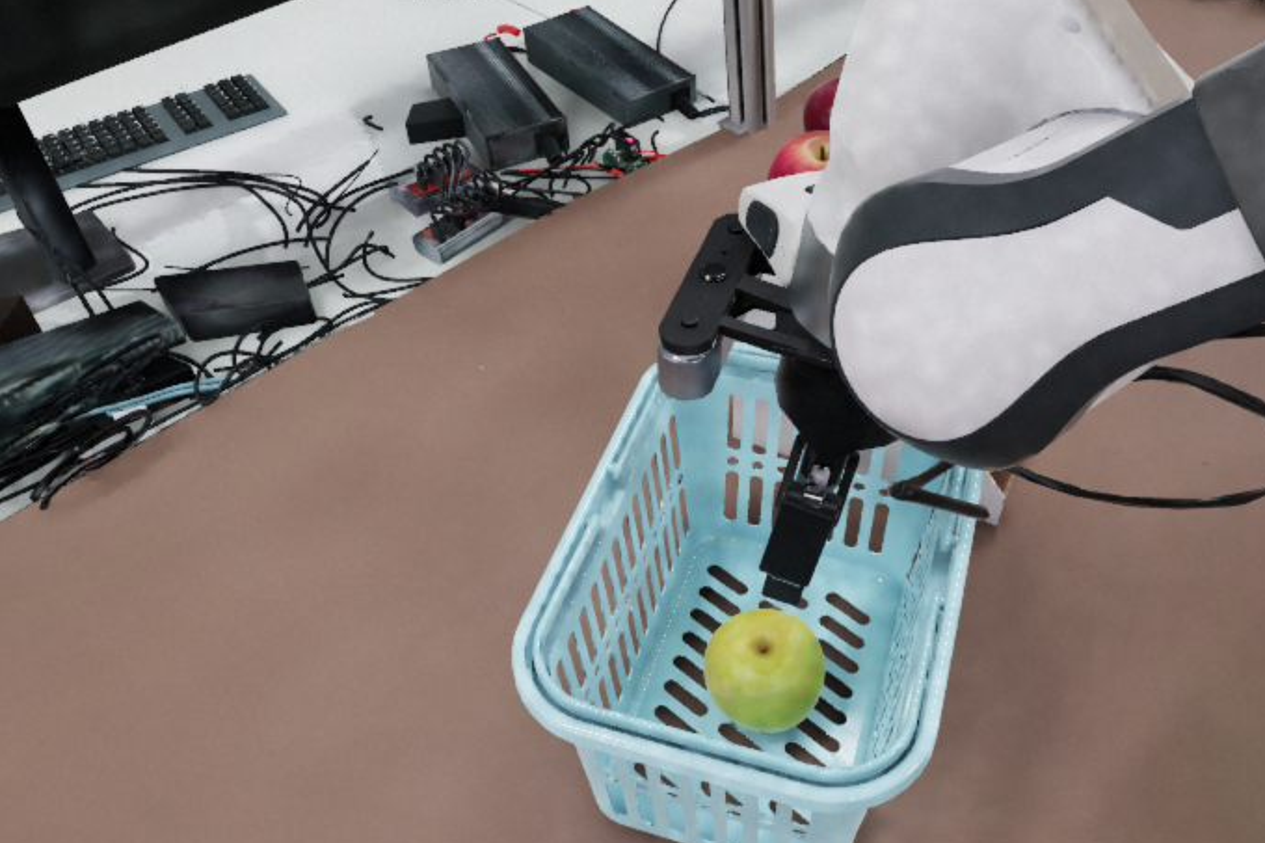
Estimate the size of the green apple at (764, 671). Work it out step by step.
Actual span ≈ 8.3 cm
Edges: (764, 608), (764, 733)
Span in the image = 733 − 608 = 125 px
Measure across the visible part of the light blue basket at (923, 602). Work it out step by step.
Actual span ≈ 24.1 cm
Edges: (569, 523), (941, 709)
Span in the image = √((941 − 569)² + (709 − 523)²) = 416 px
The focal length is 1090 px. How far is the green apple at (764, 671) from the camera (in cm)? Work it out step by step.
Depth = focal length × actual span ÷ span in the image = 1090 × 8.3 ÷ 125 = 72.4 cm
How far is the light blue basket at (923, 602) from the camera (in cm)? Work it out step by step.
Depth = focal length × actual span ÷ span in the image = 1090 × 24.1 ÷ 416 = 63.1 cm
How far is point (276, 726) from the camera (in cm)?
79.1
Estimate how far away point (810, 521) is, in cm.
53.4
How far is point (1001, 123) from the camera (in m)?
0.402
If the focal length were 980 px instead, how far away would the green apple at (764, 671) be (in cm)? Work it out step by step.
Depth = focal length × actual span ÷ span in the image = 980 × 8.3 ÷ 125 = 65.1 cm
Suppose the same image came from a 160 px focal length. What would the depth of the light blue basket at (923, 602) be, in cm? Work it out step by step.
Depth = focal length × actual span ÷ span in the image = 160 × 24.1 ÷ 416 = 9.3 cm
